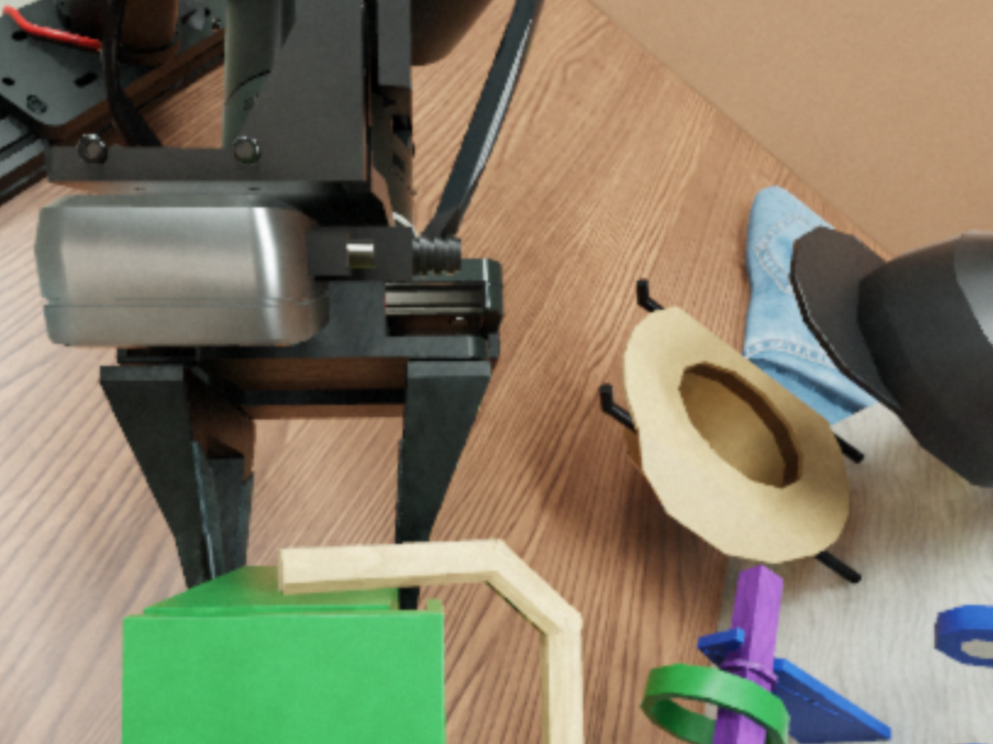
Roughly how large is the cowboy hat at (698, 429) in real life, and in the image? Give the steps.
Physical size ≈ 15.8 cm
Edge pixels: (622, 372), (839, 536)
Apparent size = √((839 - 622)² + (536 - 372)²) = 272 px
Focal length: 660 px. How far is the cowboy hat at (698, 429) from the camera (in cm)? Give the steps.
Depth = focal length · physical size / apparent size = 660 · 15.8 / 272 = 38.3 cm
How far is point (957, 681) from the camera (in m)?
0.293
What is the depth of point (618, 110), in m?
0.683
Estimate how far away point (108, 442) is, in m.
0.334
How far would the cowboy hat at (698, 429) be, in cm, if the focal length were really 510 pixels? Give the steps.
Depth = focal length · physical size / apparent size = 510 · 15.8 / 272 = 29.6 cm
